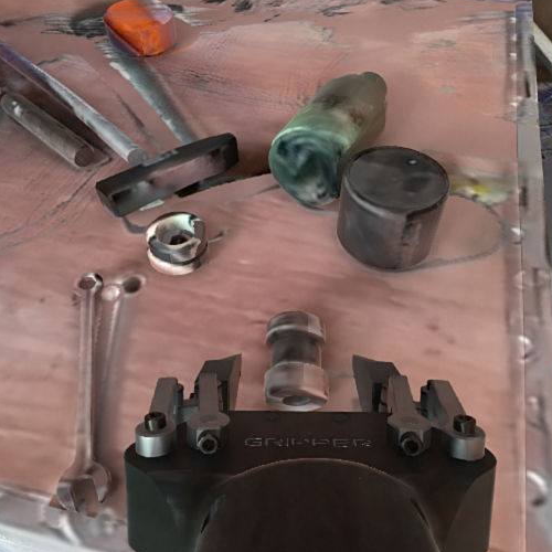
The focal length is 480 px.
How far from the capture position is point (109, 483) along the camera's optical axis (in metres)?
0.223

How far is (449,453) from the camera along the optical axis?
11.5 cm

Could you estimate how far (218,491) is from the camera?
9.6 cm

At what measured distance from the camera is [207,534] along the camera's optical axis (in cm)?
8.5

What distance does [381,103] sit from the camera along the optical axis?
0.361 m

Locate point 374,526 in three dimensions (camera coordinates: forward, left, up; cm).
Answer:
(7.3, -1.5, -3.9)

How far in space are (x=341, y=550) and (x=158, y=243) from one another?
0.826 feet

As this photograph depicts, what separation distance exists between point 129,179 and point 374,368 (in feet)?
0.753

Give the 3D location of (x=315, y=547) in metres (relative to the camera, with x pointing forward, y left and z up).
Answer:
(0.067, -0.006, -0.039)

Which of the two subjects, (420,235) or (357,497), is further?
(420,235)

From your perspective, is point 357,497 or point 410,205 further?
point 410,205

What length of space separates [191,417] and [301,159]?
0.781 feet

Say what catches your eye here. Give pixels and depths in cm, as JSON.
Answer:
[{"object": "dark grey round can", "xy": [357, 234], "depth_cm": 30.0}, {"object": "green container", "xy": [359, 103], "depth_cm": 34.4}, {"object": "combination wrench", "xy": [85, 417], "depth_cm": 24.3}]

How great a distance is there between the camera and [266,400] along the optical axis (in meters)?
0.234

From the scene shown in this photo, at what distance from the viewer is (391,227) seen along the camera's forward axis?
0.926 feet

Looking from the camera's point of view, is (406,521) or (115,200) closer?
(406,521)

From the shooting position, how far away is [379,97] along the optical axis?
1.181 feet
